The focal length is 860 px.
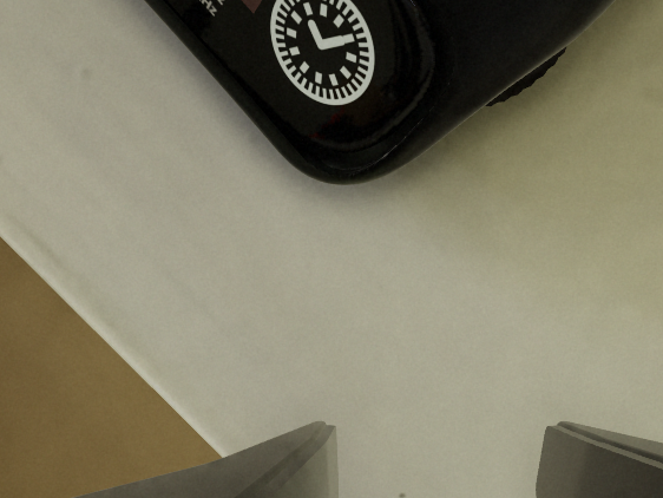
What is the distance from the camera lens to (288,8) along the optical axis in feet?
0.424

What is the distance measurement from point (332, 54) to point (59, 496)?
0.852ft

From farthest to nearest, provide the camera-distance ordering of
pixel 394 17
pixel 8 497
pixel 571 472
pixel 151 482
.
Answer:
1. pixel 8 497
2. pixel 394 17
3. pixel 571 472
4. pixel 151 482

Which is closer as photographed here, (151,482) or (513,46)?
(151,482)

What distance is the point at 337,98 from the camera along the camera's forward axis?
13.2 cm

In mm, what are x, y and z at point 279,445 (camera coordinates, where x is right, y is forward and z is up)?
(-4, 69, -16)

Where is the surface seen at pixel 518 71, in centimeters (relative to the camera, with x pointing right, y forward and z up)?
(2.8, 12.6, 2.6)

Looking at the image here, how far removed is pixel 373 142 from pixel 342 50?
15 mm

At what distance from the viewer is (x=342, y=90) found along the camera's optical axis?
0.131m

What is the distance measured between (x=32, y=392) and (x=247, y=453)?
0.294 m

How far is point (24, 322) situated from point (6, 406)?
0.033m

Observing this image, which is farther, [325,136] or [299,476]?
[325,136]

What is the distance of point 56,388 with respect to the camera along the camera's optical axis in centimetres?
33.5

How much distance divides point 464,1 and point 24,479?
281mm

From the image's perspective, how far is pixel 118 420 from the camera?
0.334m

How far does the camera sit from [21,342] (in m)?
0.335

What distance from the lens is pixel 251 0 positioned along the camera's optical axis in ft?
0.435

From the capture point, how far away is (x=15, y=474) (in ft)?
1.090

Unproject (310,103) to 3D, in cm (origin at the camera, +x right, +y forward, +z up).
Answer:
(-0.3, 13.6, 2.3)

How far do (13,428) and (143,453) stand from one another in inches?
1.97

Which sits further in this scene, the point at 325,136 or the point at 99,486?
the point at 99,486

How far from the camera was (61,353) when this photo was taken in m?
0.335

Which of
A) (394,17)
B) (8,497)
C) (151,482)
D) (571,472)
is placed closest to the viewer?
(151,482)
